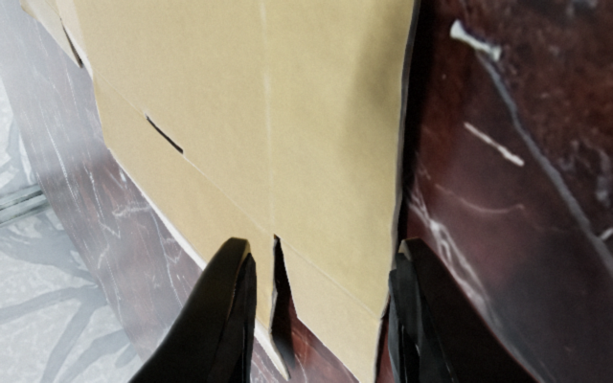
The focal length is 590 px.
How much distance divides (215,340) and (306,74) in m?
0.09

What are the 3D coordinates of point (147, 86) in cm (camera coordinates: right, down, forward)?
(-6.4, -4.2, 23.5)

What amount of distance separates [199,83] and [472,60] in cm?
10.3

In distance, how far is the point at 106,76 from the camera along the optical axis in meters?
0.27

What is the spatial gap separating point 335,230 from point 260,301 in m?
0.07

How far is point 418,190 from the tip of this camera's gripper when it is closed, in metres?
0.05

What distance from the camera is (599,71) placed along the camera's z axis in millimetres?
97

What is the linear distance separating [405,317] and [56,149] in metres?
0.56

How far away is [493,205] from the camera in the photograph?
12.8 cm

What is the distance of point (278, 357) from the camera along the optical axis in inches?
10.01

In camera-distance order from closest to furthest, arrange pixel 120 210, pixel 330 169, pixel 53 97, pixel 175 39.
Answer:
pixel 330 169 < pixel 175 39 < pixel 120 210 < pixel 53 97

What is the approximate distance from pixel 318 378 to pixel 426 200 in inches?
5.35

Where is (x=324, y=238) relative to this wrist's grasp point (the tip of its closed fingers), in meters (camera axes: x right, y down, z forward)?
(0.003, 0.001, 0.072)

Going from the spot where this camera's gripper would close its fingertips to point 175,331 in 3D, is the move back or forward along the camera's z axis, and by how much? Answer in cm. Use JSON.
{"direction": "back", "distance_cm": 3.0}

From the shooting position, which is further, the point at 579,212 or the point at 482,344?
the point at 579,212

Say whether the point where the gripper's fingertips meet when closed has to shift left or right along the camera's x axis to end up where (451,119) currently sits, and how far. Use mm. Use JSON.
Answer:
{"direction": "right", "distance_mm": 29}

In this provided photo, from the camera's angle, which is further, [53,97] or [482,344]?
[53,97]

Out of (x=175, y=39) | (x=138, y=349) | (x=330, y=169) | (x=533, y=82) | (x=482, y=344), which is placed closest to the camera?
(x=482, y=344)

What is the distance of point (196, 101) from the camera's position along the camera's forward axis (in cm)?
20.3

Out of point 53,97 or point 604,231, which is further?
point 53,97

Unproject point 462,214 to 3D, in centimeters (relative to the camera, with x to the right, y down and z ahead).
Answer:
(3.6, 0.5, 13.8)

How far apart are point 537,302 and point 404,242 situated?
47mm

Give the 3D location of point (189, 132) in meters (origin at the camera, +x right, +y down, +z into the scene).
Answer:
(-0.044, -0.022, 0.220)

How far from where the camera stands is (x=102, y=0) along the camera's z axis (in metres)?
0.23

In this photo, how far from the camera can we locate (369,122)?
0.445 feet

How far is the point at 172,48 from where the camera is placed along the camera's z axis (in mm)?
199

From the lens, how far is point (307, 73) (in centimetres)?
14.6
